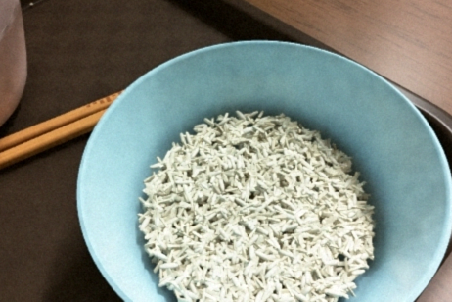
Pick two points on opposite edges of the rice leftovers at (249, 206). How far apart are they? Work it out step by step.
True size: about 9.0 cm
Edges: (142, 206), (374, 206)
Apparent size = 374 - 142 = 232 px
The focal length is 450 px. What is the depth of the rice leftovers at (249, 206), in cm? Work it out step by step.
Distance from the camera = focal length * true size / apparent size = 450 * 9.0 / 232 = 17.5 cm
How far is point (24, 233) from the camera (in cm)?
19.0
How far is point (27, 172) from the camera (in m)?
0.211
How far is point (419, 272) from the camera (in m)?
0.126
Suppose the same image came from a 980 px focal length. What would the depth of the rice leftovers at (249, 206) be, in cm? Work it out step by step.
Distance from the camera = focal length * true size / apparent size = 980 * 9.0 / 232 = 38.0 cm
